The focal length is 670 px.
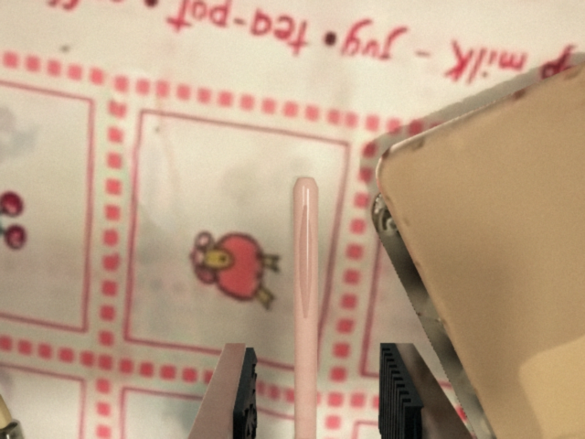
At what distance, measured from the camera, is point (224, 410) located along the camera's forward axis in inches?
5.39

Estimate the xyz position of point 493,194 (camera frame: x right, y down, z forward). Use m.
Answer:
(0.057, -0.007, 0.191)

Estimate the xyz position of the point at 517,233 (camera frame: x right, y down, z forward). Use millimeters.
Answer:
(65, 4, 192)

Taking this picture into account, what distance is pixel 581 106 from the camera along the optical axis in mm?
188

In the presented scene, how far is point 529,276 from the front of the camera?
194 millimetres

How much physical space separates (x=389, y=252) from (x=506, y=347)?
0.04 meters

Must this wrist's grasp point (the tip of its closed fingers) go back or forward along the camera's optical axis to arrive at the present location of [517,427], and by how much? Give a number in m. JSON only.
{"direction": "forward", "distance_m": 0.021}

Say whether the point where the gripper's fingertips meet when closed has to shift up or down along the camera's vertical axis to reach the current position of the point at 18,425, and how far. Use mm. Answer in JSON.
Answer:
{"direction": "down", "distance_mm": 19}

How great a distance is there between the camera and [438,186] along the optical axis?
19.1 cm

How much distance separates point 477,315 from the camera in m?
0.20

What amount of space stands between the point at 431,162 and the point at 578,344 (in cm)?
7.0

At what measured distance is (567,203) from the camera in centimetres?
19.1

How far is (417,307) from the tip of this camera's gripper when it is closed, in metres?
0.04

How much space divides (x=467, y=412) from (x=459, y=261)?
4.7cm

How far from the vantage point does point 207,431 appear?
0.419ft

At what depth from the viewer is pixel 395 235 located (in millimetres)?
194

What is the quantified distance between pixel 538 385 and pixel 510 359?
1.2 centimetres

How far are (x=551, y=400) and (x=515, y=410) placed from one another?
0.01 metres

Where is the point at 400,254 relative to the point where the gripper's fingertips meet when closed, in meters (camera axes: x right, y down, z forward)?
(0.024, -0.035, 0.015)

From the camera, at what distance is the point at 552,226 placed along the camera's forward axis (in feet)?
0.63

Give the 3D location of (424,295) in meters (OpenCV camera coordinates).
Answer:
(0.039, 0.022, 0.196)

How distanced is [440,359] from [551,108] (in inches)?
3.13
